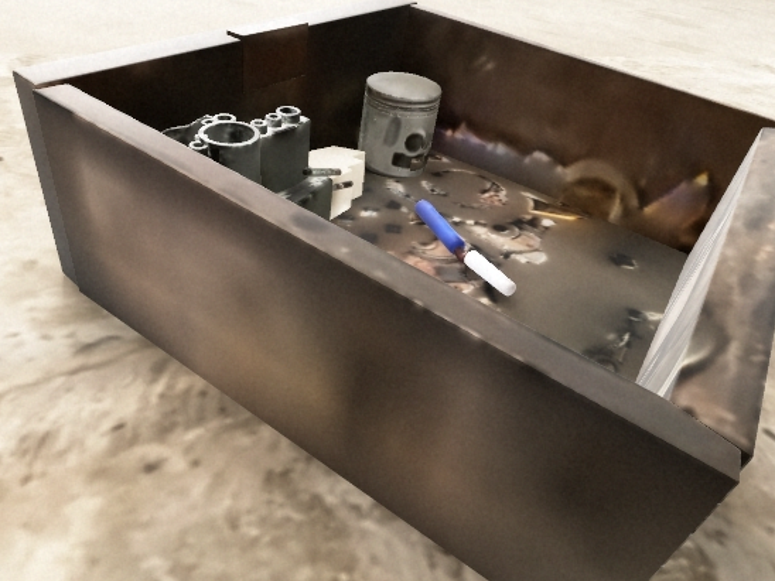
I'm about to grab the grey metal cylinder located at (x=399, y=125). How wide is it in cm?

5.0

Camera-to-blue white cylinder located at (x=481, y=269) range in cm?

30.8

Along whichever side is longest, how long is the grey metal cylinder located at (x=399, y=125) in cm?

7.0

